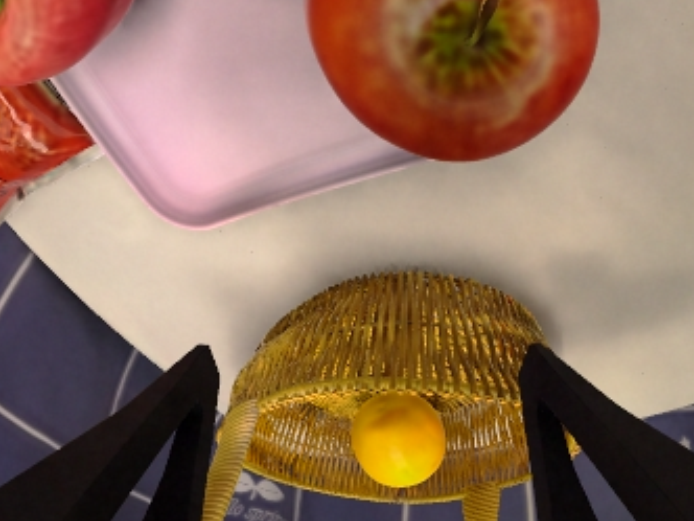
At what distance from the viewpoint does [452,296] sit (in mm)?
228

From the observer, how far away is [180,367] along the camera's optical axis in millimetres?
89

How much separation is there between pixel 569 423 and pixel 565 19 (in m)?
0.09

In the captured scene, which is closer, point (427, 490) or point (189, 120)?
point (189, 120)

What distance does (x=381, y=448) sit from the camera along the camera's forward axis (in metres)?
0.29

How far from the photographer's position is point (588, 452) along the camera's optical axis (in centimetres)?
6.7

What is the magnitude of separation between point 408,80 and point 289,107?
97mm

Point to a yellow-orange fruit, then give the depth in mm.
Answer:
(408, 444), 293 mm

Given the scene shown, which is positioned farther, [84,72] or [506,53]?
[84,72]

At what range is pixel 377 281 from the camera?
0.809 feet

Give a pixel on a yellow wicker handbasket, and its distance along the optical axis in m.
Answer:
(356, 363), 0.192 m

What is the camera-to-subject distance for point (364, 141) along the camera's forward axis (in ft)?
0.60

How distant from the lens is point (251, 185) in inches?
8.11

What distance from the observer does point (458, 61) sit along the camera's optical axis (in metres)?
0.09

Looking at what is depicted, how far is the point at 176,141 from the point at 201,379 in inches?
5.59

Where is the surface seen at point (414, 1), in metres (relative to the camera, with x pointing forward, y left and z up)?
(0.079, -0.015, 0.057)

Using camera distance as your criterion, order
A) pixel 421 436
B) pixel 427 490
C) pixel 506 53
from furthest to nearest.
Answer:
pixel 427 490 > pixel 421 436 > pixel 506 53

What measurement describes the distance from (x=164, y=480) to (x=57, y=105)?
188 millimetres

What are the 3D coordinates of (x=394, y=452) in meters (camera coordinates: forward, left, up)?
(0.292, -0.035, -0.146)
